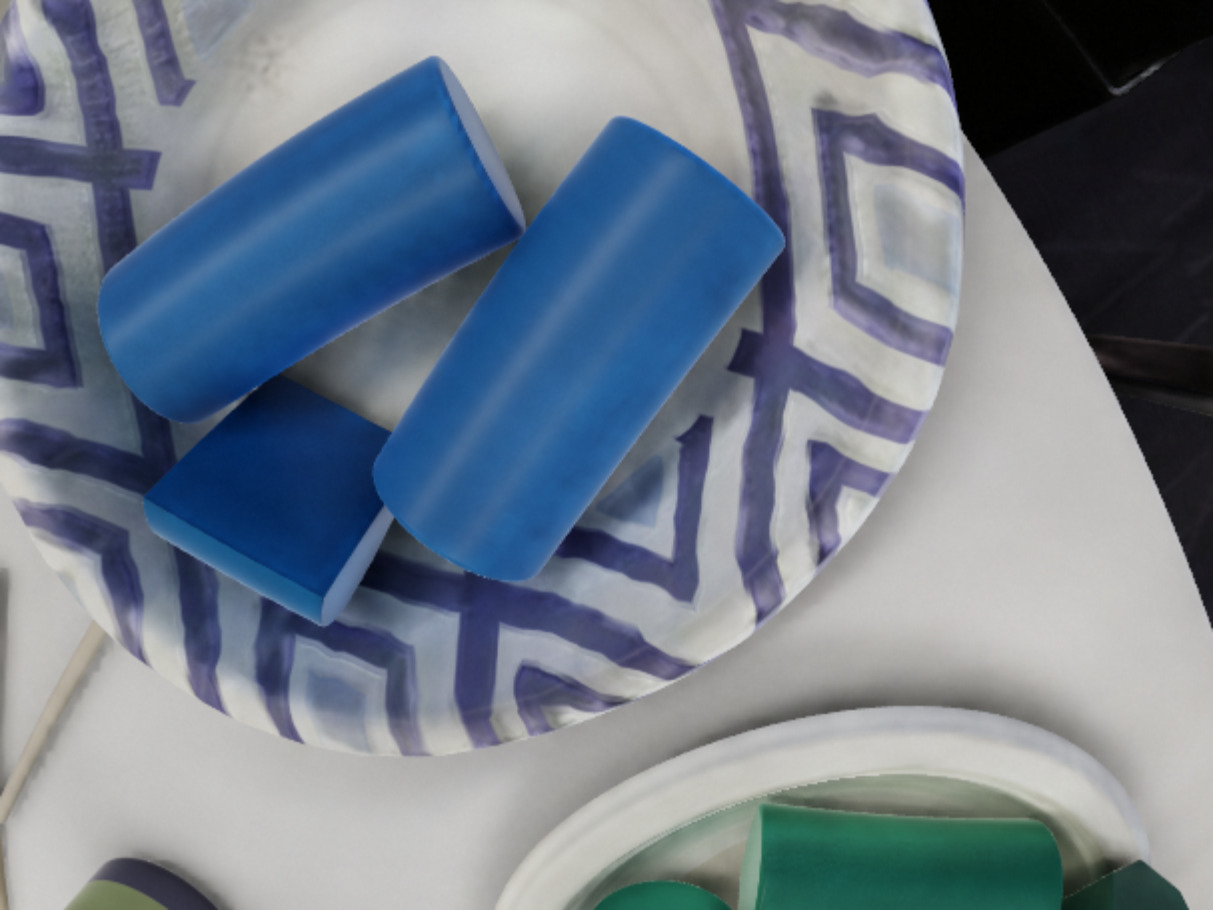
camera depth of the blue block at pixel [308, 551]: 93 millimeters
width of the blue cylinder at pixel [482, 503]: 28 millimeters
